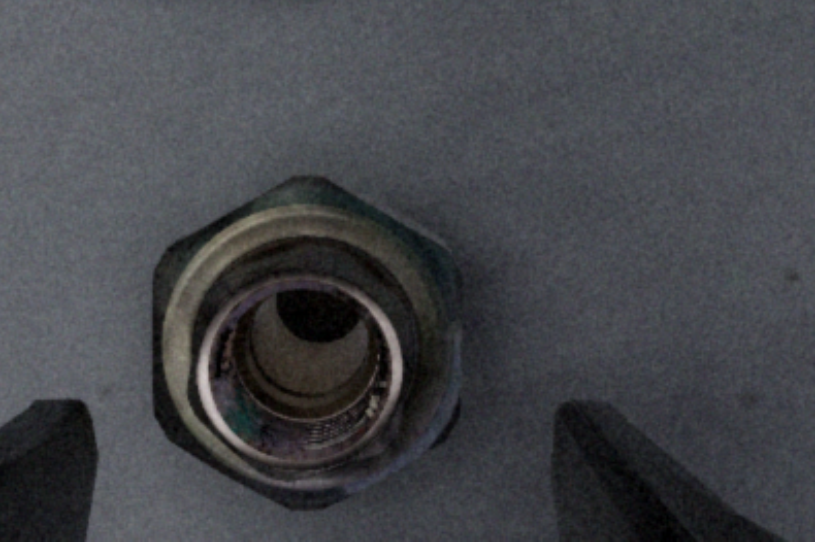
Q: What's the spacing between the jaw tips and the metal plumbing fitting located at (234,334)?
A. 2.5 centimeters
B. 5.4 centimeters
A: A.
